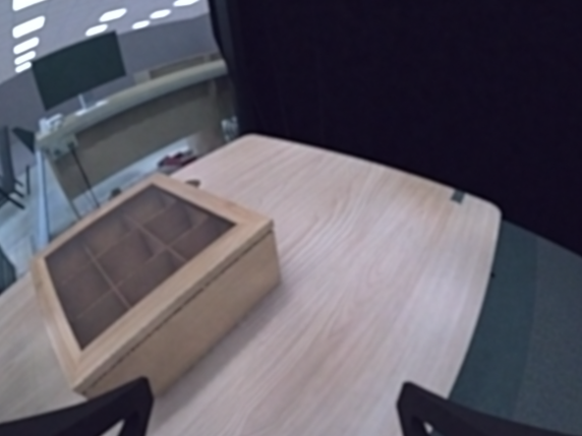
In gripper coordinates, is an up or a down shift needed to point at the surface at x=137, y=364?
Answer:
down
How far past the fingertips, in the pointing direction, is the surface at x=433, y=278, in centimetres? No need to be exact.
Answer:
20
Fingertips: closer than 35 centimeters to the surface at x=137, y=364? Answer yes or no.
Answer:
yes
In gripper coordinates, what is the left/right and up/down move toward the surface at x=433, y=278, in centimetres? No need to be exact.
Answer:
right: 19 / down: 3
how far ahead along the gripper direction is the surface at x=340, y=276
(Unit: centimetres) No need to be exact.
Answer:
22
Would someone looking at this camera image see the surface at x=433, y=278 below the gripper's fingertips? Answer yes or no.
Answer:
no
